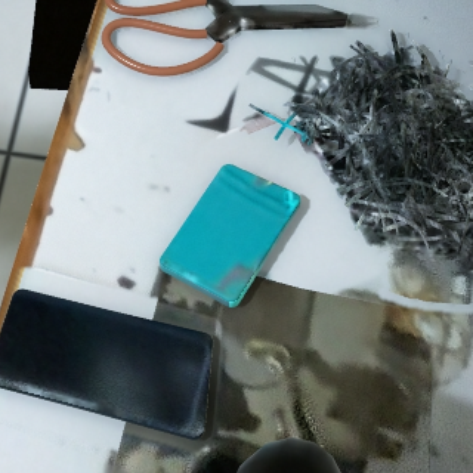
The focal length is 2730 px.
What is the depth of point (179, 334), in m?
2.03
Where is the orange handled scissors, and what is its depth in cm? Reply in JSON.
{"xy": [254, 15], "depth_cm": 217.9}
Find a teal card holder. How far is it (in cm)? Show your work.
Location: (226, 235)
Opposite edges: (193, 209), (268, 257)
Apparent size = sqrt((268 - 193)**2 + (257 - 209)**2) = 89 px
Physical size ~ 7.0 cm
Depth = focal length * physical size / apparent size = 2730 * 7.0 / 89 = 214.7 cm
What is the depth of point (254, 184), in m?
2.09
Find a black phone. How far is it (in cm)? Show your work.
Location: (172, 376)
Opposite edges: (0, 332), (208, 389)
Apparent size = sqrt((208 - 0)**2 + (389 - 332)**2) = 216 px
Physical size ~ 16.2 cm
Depth = focal length * physical size / apparent size = 2730 * 16.2 / 216 = 204.8 cm
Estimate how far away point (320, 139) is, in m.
2.12
